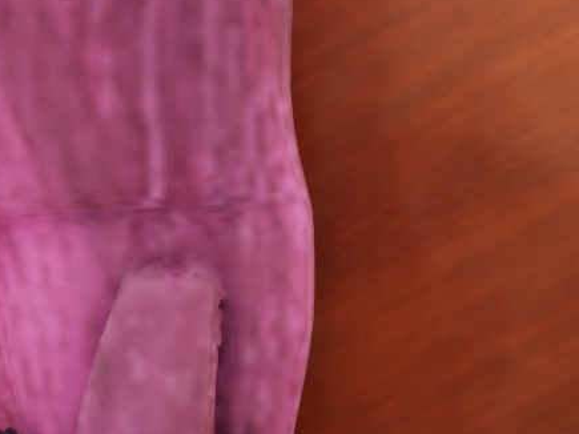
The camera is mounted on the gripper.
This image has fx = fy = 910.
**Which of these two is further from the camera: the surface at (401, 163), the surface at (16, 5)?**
The surface at (401, 163) sits farther back.

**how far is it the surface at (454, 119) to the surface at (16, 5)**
7.1 cm

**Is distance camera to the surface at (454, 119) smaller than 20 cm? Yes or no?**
Yes

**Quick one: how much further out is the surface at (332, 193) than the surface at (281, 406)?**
Just about 4.7 cm.

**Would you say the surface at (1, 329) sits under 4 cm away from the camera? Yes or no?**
No

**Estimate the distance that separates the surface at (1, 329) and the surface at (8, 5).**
Straight line: 3.1 cm.

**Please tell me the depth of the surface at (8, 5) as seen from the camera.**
Roughly 7.1 cm from the viewpoint.

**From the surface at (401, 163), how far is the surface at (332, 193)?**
Around 1.0 cm.

